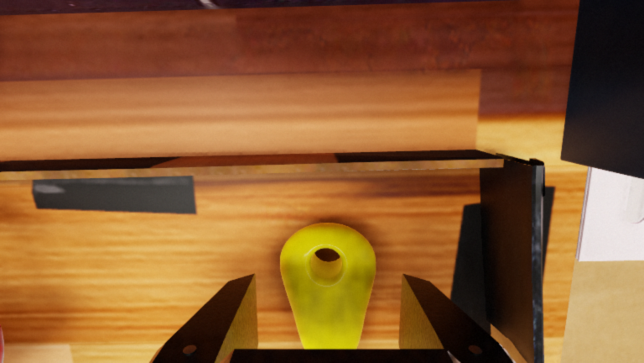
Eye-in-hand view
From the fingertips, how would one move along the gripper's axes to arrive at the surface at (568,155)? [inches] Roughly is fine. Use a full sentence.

The three-part move needed to put the fingertips on the surface at (568,155) is 3 inches right, 2 inches up and 0 inches forward.

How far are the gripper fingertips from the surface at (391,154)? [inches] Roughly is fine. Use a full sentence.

The gap between the jaw tips and the surface at (391,154) is about 2 inches.

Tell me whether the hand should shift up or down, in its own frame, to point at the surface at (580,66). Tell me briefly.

Move the gripper up.

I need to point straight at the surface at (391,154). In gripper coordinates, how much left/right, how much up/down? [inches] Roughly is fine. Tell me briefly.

Go 1 inch right and 2 inches up.

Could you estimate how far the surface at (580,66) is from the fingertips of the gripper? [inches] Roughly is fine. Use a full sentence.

From the fingertips, the distance to the surface at (580,66) comes to 4 inches.

